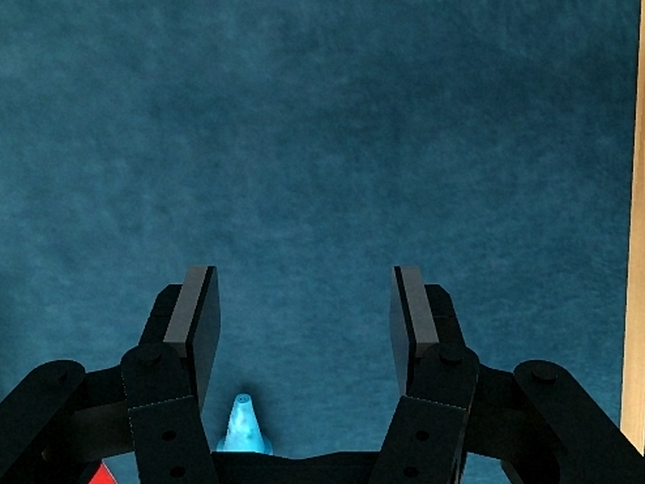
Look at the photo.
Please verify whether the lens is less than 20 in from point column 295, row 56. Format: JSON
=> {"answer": true}
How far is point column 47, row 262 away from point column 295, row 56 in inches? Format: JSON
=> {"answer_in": 6.2}
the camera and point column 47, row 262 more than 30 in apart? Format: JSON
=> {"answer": false}
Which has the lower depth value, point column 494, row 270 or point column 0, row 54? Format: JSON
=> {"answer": "point column 0, row 54"}
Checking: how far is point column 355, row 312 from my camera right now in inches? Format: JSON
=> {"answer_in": 14.8}
